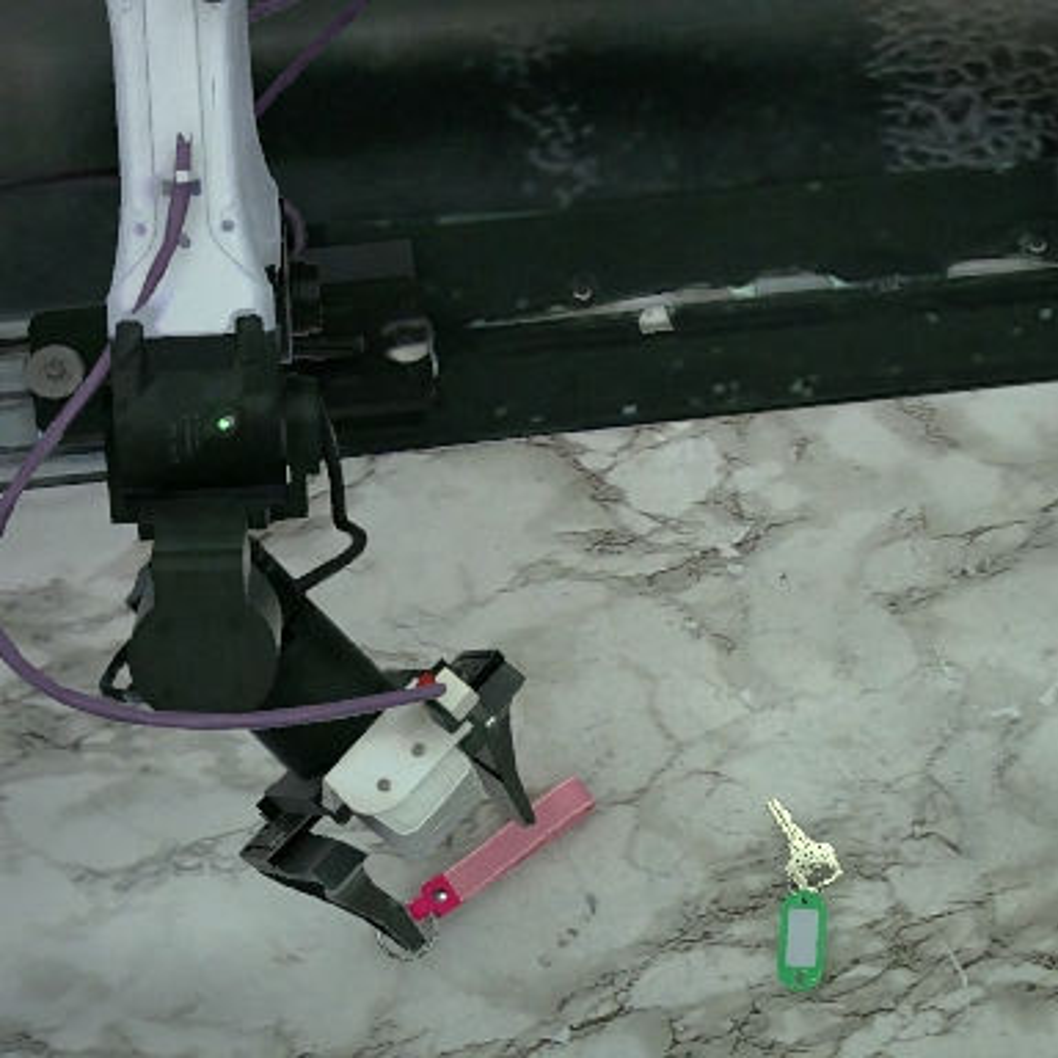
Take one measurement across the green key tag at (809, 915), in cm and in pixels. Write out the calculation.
Physical size ~ 7.7 cm
Opposite edges: (804, 832), (814, 985)
Size in the image = sqrt((814 - 804)**2 + (985 - 832)**2) = 153 px
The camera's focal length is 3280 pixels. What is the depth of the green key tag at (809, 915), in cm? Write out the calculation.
Depth = focal length * physical size / size in the image = 3280 * 7.7 / 153 = 165.1 cm
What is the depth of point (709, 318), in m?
1.711
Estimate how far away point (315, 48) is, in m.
1.593
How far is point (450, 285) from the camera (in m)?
1.708
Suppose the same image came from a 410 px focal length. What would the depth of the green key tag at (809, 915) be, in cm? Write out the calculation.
Depth = focal length * physical size / size in the image = 410 * 7.7 / 153 = 20.6 cm
